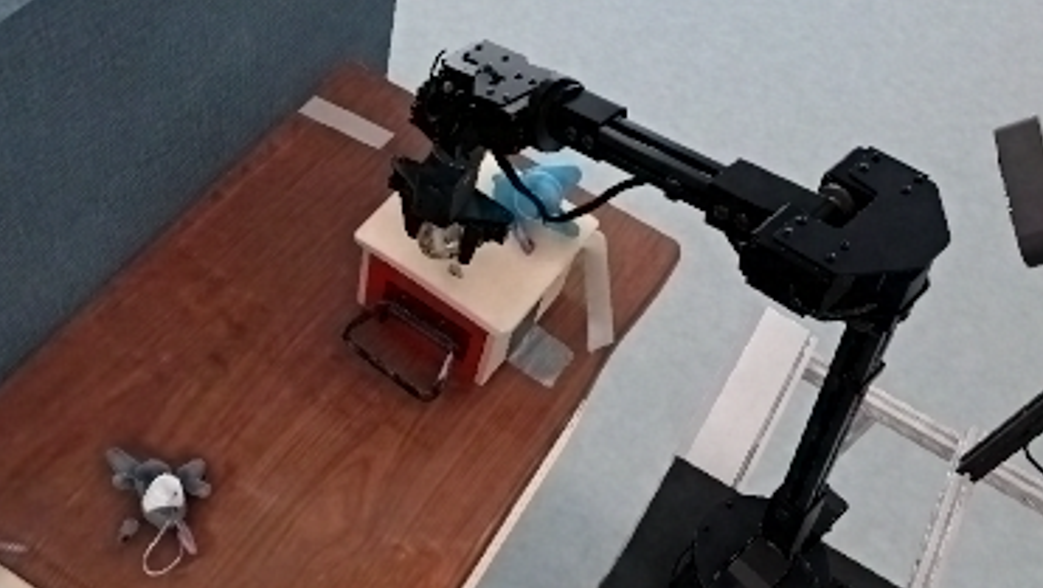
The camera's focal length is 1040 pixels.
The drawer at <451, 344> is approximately 77 mm in width.
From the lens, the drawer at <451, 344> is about 868 mm away.
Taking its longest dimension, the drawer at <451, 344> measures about 113 mm.
